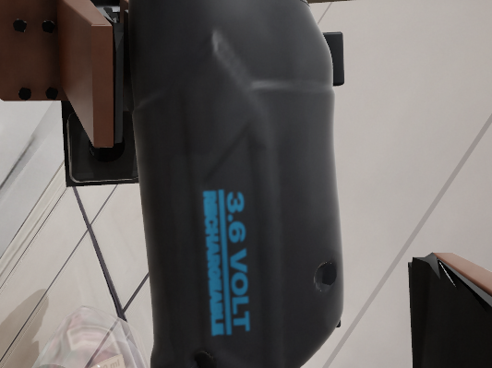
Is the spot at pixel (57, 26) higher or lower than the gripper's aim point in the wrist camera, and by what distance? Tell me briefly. Estimate: 64 mm up.
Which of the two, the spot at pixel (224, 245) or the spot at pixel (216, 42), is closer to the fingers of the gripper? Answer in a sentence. It's the spot at pixel (224, 245).
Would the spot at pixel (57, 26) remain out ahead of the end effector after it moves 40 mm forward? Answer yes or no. yes
